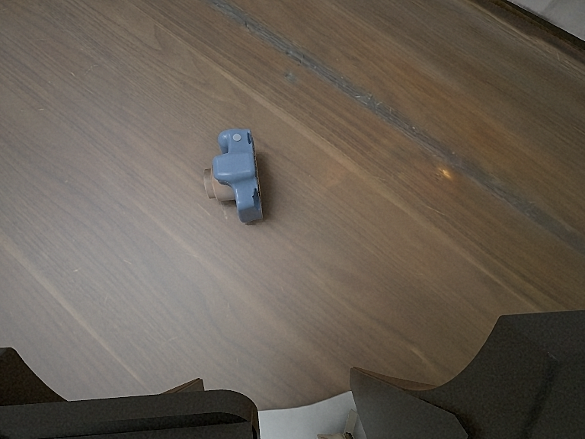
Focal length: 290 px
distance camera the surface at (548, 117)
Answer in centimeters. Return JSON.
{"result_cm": 35}

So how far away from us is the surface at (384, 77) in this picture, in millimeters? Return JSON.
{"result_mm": 351}

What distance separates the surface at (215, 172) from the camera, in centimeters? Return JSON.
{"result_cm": 24}

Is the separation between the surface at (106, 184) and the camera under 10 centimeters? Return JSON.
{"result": false}

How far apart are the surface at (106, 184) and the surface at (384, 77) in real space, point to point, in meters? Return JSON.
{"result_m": 0.34}

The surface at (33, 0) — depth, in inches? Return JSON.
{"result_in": 14}

